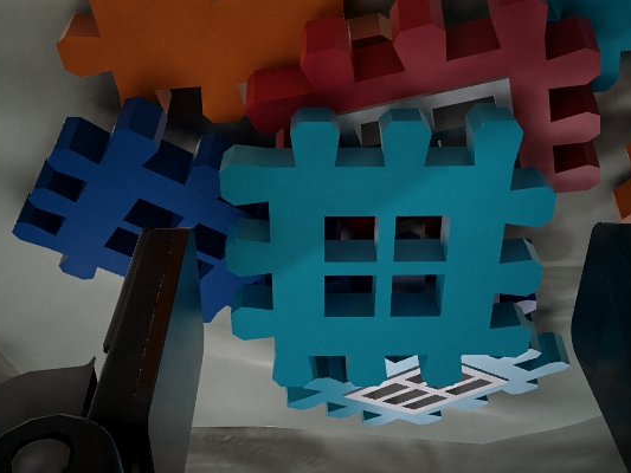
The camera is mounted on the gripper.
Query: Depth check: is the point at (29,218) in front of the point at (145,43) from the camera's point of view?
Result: nope
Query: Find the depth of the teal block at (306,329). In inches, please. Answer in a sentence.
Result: In this image, the depth of the teal block at (306,329) is roughly 4.7 inches.
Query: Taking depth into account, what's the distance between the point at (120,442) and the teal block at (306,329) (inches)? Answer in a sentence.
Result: The point at (120,442) and the teal block at (306,329) are 2.0 inches apart.
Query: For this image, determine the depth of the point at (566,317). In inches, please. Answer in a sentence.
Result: The z-distance from the camera to the point at (566,317) is 6.3 inches.
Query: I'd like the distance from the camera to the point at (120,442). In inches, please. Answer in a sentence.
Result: The point at (120,442) lies at roughly 2.8 inches from the camera.
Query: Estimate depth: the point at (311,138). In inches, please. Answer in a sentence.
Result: From the lens, the point at (311,138) is about 4.0 inches away.
